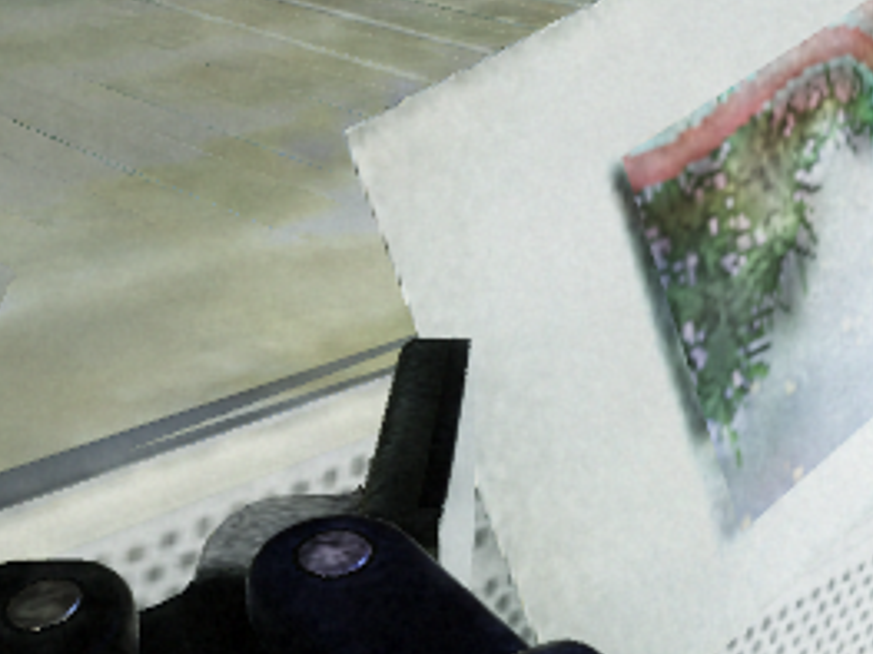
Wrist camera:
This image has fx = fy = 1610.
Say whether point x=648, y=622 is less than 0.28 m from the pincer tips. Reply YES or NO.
YES.
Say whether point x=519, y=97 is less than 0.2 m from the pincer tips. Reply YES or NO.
YES.
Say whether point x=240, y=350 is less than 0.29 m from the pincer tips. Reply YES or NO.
YES.
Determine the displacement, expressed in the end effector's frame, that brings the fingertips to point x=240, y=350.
Left 0.087 m; down 0.034 m; forward 0.082 m.
